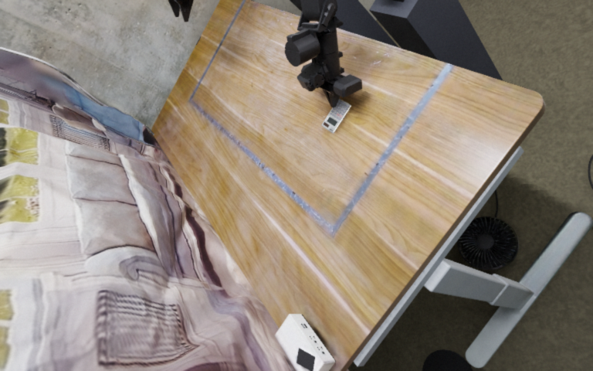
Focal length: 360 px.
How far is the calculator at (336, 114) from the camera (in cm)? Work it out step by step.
Actual span ≈ 8.6 cm
Endpoints: (327, 129), (345, 102)
Span in pixels = √((345 − 327)² + (129 − 102)²) = 32 px
Depth = focal length × actual span ÷ span in pixels = 360 × 8.6 ÷ 32 = 96.8 cm
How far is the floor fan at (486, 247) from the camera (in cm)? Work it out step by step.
Actual span ≈ 20.7 cm
Endpoints: (473, 266), (506, 222)
Span in pixels = √((506 − 473)² + (266 − 222)²) = 55 px
Depth = focal length × actual span ÷ span in pixels = 360 × 20.7 ÷ 55 = 135.5 cm
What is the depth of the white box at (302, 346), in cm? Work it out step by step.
Actual span ≈ 8.2 cm
Endpoints: (288, 357), (318, 335)
Span in pixels = √((318 − 288)² + (357 − 335)²) = 37 px
Depth = focal length × actual span ÷ span in pixels = 360 × 8.2 ÷ 37 = 79.8 cm
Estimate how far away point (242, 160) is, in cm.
121.6
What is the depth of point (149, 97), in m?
1.747
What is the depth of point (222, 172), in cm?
127.6
